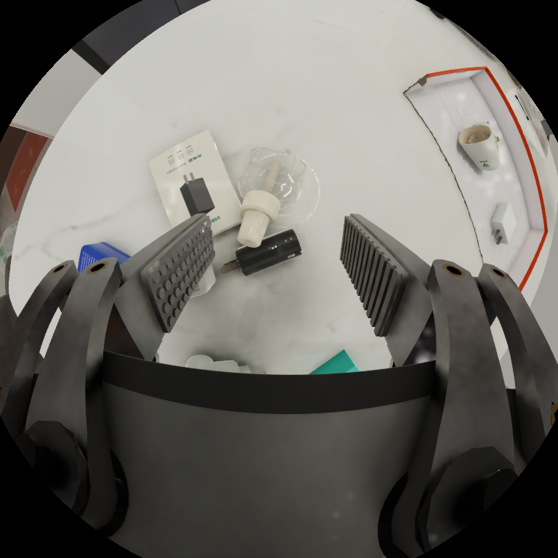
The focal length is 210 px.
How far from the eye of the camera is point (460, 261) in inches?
7.74

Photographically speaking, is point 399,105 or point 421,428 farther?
point 399,105

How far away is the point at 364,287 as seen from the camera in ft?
0.225

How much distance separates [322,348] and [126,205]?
0.234 m

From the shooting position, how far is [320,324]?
0.642 feet

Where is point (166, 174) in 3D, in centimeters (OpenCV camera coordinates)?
(-8.4, -7.8, 13.1)

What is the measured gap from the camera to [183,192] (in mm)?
136

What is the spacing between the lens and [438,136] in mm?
158

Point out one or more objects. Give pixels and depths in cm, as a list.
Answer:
- black charger (275, 244): 13.9 cm
- clear repellent liquid bottle (286, 175): 13.2 cm
- white repellent heater (484, 158): 13.8 cm
- white charger (498, 223): 17.1 cm

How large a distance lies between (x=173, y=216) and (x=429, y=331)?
161 millimetres

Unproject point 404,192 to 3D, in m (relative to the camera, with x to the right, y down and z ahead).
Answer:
(0.123, -0.084, 0.173)

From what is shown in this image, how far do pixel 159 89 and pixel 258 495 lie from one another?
0.863 ft

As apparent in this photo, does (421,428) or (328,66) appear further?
(328,66)

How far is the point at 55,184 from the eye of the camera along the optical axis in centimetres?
13.4

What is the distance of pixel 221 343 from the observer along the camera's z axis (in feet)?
0.630

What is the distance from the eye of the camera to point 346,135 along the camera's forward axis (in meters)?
0.157

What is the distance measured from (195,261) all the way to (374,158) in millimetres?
182

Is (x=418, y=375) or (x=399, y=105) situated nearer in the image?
(x=418, y=375)
